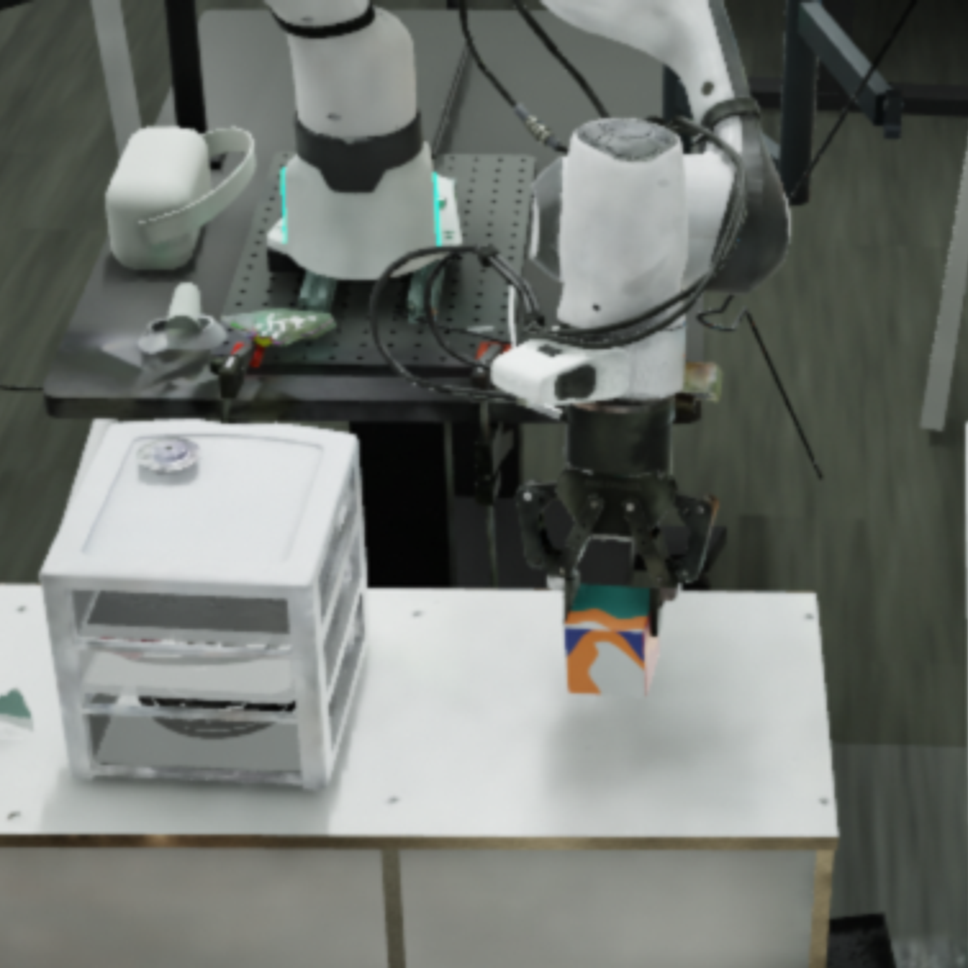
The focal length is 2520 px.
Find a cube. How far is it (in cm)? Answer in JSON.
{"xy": [620, 617], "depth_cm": 176.6}
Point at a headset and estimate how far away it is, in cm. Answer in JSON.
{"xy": [155, 209], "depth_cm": 244.4}
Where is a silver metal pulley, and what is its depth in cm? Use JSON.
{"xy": [165, 453], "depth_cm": 176.4}
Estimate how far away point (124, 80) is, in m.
3.45
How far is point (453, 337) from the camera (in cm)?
238.2
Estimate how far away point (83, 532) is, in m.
1.70
